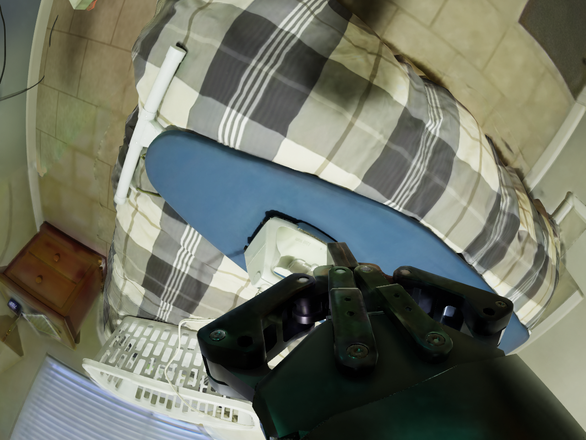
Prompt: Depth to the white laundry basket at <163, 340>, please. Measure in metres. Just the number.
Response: 0.736

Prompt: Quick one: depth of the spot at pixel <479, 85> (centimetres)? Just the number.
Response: 90.3

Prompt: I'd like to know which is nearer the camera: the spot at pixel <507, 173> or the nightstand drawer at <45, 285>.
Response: spot at pixel <507, 173>

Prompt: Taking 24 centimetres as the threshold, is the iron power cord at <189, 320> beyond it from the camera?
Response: yes

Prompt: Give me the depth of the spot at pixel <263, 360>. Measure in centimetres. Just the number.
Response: 8.0

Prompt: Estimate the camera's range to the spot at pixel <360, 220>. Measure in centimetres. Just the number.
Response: 46.2

